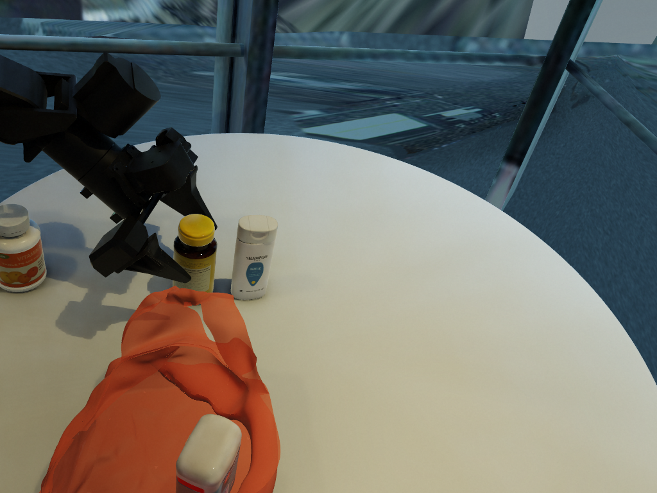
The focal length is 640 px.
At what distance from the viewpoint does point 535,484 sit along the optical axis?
680 mm

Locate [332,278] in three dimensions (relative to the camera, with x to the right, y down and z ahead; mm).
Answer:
(5, 43, 853)

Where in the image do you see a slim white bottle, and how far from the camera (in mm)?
(254, 285), 780 mm

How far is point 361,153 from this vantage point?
109.0cm

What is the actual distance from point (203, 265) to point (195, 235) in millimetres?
44

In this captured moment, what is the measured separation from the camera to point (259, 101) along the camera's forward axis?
5.331 feet

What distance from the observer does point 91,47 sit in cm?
146.0

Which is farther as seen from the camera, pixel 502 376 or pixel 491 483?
pixel 502 376

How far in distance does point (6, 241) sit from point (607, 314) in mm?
781

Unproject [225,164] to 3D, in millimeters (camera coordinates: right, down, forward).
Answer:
(-161, -129, 998)

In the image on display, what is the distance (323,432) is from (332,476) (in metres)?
0.049

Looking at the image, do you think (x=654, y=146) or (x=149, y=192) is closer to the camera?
(x=149, y=192)

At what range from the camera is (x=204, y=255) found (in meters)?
0.726

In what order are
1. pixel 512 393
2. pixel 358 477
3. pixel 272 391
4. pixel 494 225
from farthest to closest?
pixel 494 225 > pixel 512 393 > pixel 272 391 > pixel 358 477

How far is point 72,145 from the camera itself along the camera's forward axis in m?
0.648

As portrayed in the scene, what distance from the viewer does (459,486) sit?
66.2 centimetres

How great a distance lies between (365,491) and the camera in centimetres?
63.9

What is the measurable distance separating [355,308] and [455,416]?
7.26 inches
